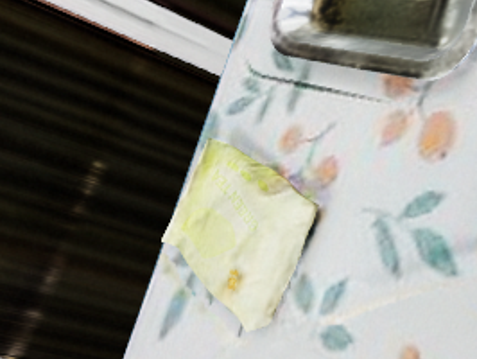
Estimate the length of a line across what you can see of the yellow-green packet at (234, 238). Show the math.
Real size ≈ 9.1 cm
Endpoints: (210, 292), (268, 167)
Apparent size = √((268 − 210)² + (292 − 167)²) = 138 px
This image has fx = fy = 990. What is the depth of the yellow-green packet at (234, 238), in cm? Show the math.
Depth = focal length × real size ÷ apparent size = 990 × 9.1 ÷ 138 = 65.3 cm
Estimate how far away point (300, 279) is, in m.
0.610
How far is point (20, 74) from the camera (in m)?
1.103
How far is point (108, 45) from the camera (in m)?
1.133
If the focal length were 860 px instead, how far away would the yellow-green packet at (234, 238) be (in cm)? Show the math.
Depth = focal length × real size ÷ apparent size = 860 × 9.1 ÷ 138 = 56.7 cm
